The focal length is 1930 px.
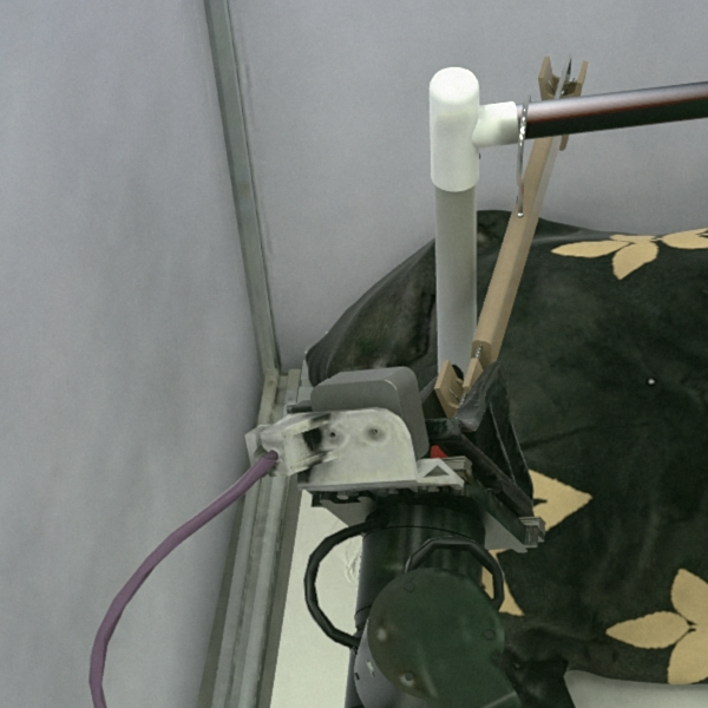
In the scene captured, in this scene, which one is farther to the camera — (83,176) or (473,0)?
(473,0)

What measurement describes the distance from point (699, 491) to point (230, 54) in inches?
17.95

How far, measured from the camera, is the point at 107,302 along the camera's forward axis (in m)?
1.143

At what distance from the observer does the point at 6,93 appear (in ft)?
3.074

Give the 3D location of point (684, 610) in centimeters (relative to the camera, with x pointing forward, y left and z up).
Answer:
(132.8, -22.8, -17.7)

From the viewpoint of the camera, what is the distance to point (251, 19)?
4.617 feet

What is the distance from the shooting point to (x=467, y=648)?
788mm

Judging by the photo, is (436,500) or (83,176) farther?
(83,176)

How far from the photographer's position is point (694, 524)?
1.287 metres

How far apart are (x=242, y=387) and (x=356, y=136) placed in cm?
23.7

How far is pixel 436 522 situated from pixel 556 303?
0.517m

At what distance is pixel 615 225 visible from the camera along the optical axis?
152.2 cm

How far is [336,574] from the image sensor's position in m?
1.459

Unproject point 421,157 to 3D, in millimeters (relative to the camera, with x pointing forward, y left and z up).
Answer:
(1489, -52, 152)

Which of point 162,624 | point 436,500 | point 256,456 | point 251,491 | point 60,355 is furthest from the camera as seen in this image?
point 251,491

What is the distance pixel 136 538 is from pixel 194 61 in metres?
0.342

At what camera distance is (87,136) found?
108.5 cm

